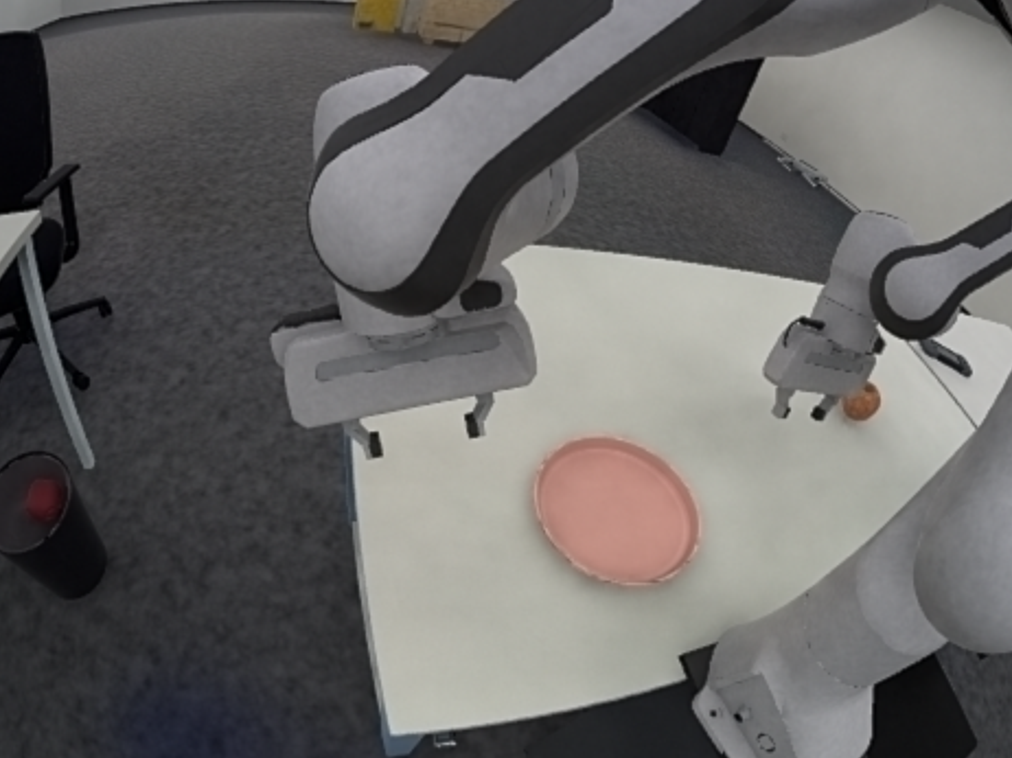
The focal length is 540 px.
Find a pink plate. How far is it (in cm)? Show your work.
Location: (594, 526)
Edge pixels: (554, 449), (678, 573)
Size in pixels = √((678 − 554)² + (573 − 449)²) = 175 px
Actual size ≈ 20.0 cm
Depth = focal length × actual size / size in pixels = 540 × 20.0 / 175 = 61.7 cm
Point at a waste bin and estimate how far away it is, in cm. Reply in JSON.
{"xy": [33, 531], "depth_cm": 78.2}
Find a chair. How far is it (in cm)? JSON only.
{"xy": [51, 259], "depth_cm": 104.6}
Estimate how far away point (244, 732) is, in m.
0.850
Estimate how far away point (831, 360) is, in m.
0.640
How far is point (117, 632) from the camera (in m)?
0.868
